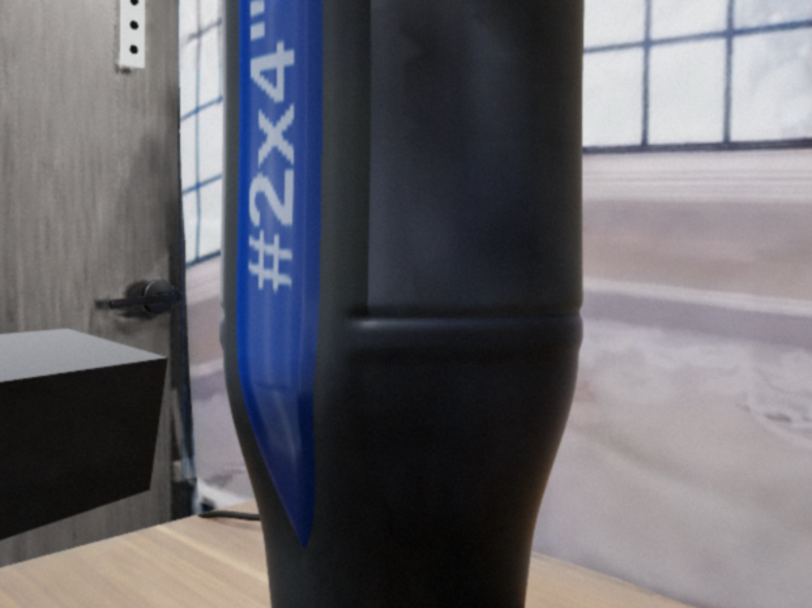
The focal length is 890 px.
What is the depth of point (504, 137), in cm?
6.9
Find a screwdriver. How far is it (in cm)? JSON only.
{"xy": [448, 351], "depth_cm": 6.7}
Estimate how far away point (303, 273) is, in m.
0.069
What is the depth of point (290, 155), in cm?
6.9
